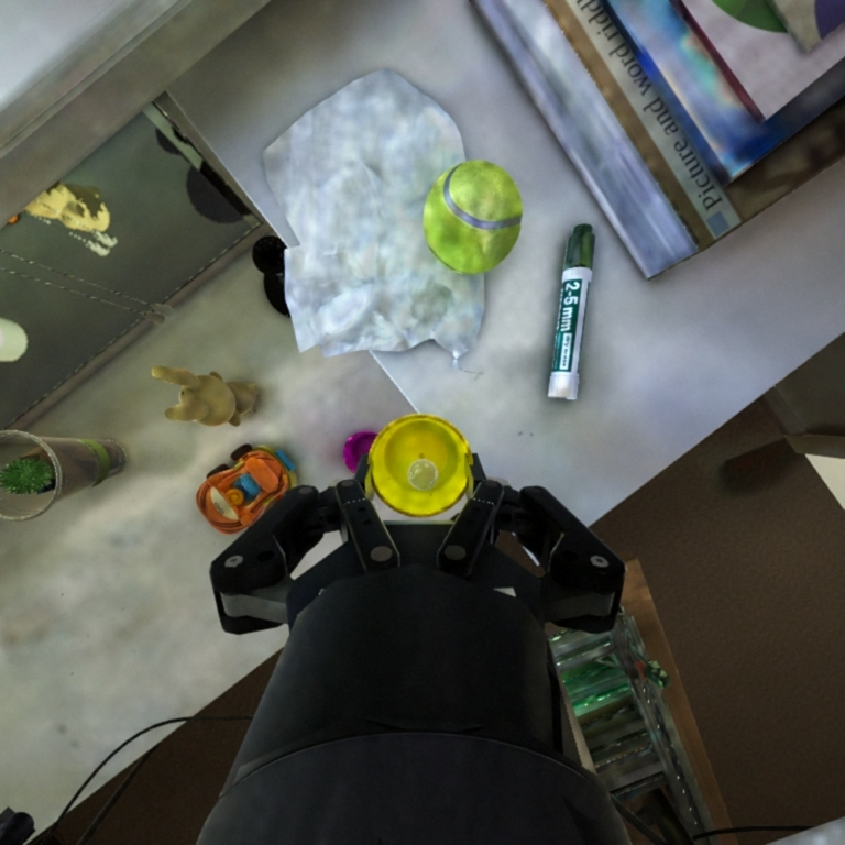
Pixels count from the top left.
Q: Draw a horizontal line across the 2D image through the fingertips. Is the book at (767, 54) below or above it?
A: above
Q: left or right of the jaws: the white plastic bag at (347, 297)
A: left
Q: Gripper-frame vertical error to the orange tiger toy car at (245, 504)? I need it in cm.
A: 15.0 down
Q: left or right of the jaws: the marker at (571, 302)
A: right
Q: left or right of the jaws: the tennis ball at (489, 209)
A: right
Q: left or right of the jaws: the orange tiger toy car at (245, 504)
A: left
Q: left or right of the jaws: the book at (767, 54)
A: right
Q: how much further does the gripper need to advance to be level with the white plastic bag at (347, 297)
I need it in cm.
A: 7.1
